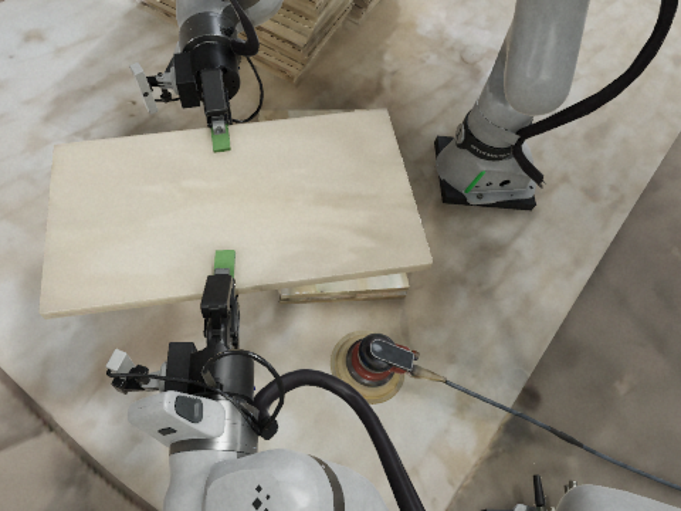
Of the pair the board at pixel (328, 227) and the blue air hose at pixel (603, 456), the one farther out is the blue air hose.
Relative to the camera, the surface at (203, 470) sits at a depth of 0.530 metres.
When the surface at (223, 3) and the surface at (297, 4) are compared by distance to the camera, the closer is the surface at (223, 3).
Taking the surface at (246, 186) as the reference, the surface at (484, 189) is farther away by 0.548 metres.
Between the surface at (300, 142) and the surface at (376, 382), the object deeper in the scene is the surface at (376, 382).
